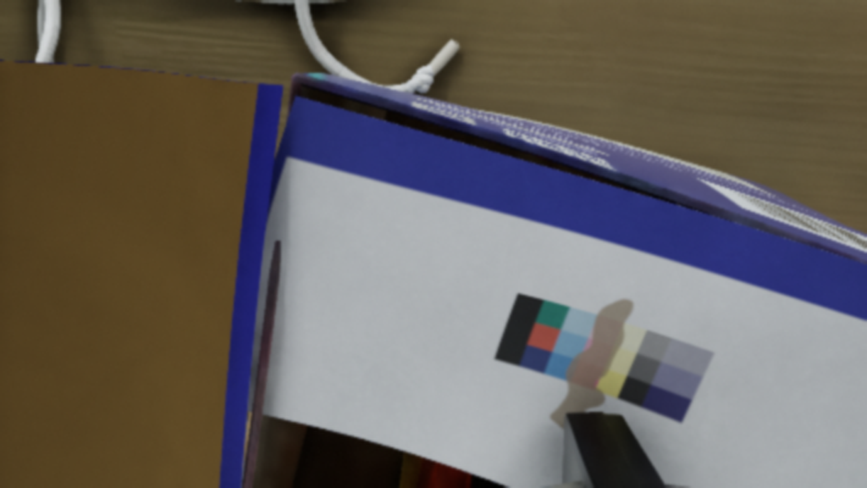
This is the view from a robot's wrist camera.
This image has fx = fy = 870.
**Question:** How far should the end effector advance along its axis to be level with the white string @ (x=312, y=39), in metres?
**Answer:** Roughly 0.223 m.

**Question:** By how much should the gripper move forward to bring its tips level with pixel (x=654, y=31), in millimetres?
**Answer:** About 235 mm.

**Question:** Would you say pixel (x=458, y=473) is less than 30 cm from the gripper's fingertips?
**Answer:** Yes.

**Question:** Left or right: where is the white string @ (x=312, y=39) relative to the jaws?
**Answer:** Left, I think.

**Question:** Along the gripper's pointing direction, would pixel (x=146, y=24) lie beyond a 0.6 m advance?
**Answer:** No.

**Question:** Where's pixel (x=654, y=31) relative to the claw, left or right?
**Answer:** Right, no doubt.

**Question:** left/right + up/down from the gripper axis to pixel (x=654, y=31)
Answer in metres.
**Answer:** It's 0.069 m right and 0.094 m up in the gripper's frame.

